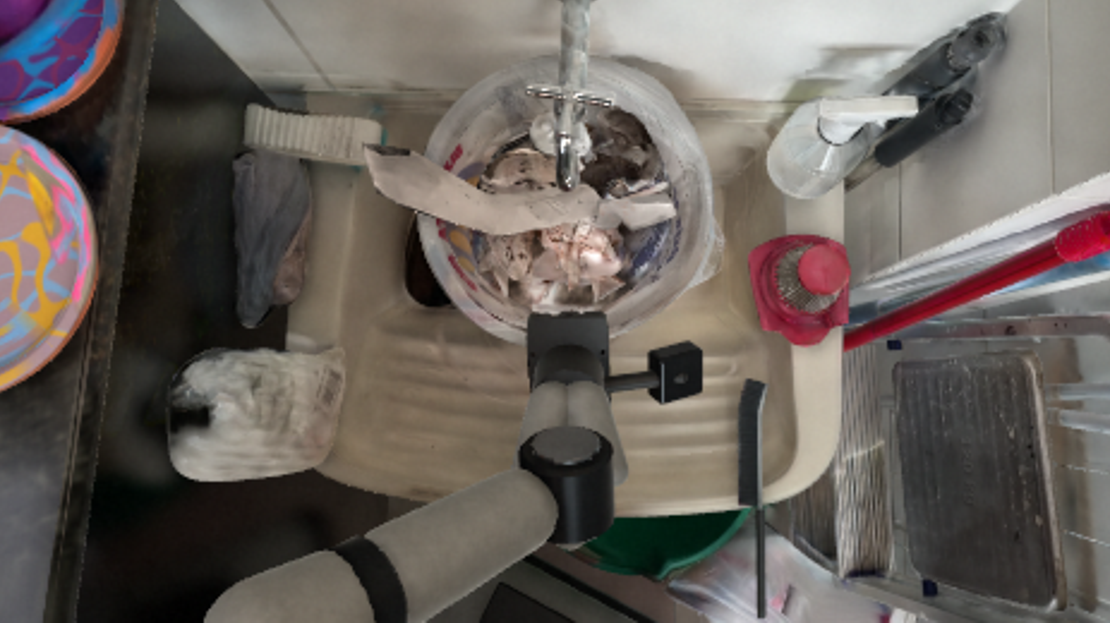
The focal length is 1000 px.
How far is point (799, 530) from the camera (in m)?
1.659
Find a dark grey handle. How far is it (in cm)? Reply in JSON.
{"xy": [960, 58], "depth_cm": 81.7}
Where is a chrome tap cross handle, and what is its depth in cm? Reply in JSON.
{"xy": [566, 101], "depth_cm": 68.2}
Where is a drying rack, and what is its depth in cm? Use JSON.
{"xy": [1056, 418], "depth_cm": 103.2}
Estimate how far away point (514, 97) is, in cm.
92.9
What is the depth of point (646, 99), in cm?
90.9
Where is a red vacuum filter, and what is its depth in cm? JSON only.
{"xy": [801, 305], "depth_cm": 97.0}
